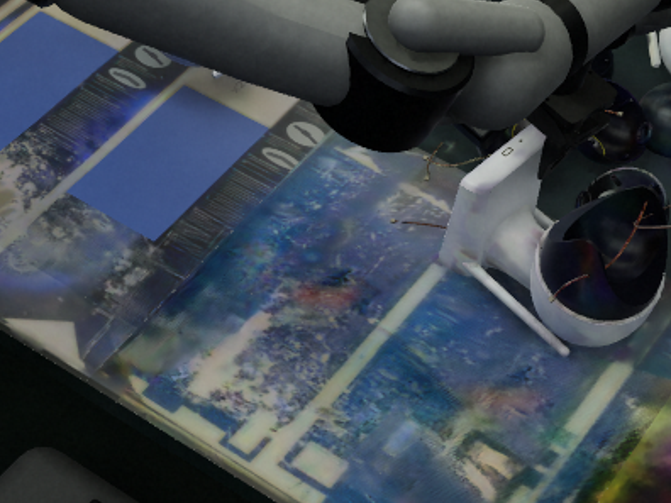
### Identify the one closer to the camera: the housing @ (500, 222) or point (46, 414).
The housing @ (500, 222).

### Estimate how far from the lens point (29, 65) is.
1.55 m.

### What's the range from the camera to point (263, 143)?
1.47 m.

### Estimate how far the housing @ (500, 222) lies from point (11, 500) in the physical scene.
0.84 m.

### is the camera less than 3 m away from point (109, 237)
Yep.

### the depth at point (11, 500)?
1.84 m.

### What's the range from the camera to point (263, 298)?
1.35 m.

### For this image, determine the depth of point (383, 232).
1.39 m.

